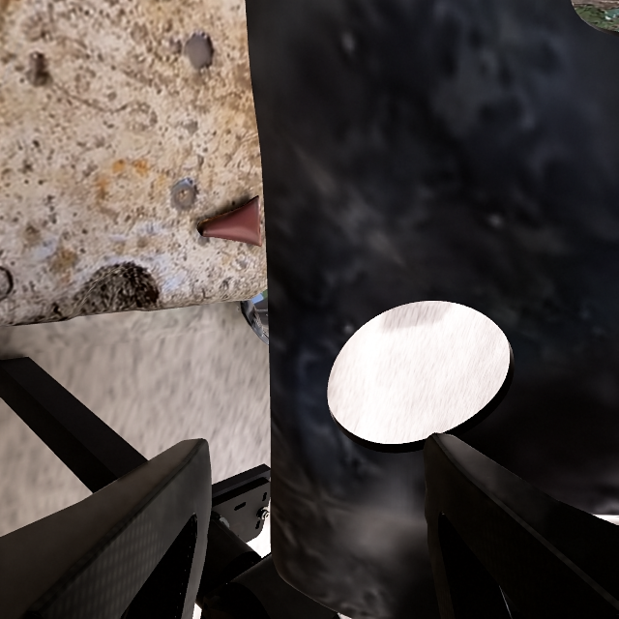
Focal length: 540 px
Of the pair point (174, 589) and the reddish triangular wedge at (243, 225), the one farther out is the reddish triangular wedge at (243, 225).
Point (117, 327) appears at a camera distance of eighty-four centimetres.
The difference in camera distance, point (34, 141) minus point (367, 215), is nineteen centimetres.
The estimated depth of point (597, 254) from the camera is ten centimetres.
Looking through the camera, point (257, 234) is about forty-four centimetres away.
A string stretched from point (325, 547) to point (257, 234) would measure thirty-three centimetres.
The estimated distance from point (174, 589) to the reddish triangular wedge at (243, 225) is thirty-six centimetres.
